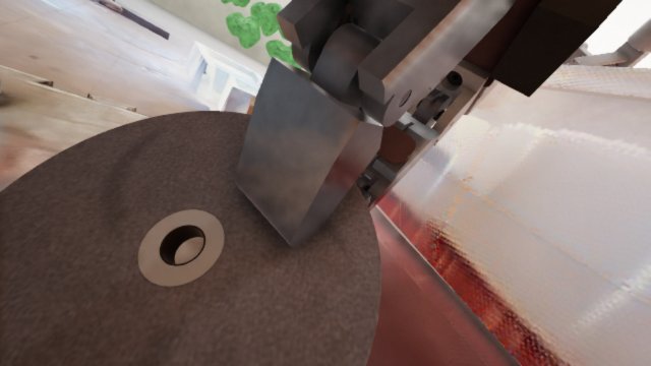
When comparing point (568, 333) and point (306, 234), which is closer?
point (306, 234)

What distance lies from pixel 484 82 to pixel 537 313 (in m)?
0.232

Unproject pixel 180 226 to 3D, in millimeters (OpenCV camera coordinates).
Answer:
(-56, 17, 89)

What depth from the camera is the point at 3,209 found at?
0.279 feet

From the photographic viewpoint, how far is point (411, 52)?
0.048 meters

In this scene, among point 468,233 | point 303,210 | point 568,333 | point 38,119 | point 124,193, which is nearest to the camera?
point 303,210

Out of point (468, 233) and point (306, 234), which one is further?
point (468, 233)

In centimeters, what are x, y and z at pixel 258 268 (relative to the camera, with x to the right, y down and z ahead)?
(-2.4, 3.1, 8.4)

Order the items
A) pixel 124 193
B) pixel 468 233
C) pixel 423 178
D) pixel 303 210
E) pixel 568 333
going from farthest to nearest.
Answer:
pixel 423 178 > pixel 468 233 > pixel 568 333 > pixel 124 193 > pixel 303 210

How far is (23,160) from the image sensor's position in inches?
5.87

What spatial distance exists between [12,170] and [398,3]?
224 millimetres

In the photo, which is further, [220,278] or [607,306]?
[607,306]

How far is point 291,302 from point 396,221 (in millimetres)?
347

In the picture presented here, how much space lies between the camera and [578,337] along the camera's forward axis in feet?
0.666

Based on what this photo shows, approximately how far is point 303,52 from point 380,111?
29mm

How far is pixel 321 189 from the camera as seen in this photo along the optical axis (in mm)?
66

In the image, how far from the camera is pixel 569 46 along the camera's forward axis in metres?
0.103

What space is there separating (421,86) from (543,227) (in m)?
0.276

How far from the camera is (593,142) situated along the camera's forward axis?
22.4 cm

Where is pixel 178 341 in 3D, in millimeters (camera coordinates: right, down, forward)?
(-44, 47, 70)

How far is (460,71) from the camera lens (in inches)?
5.98

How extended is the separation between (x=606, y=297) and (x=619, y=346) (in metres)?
0.035

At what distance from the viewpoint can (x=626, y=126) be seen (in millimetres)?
210
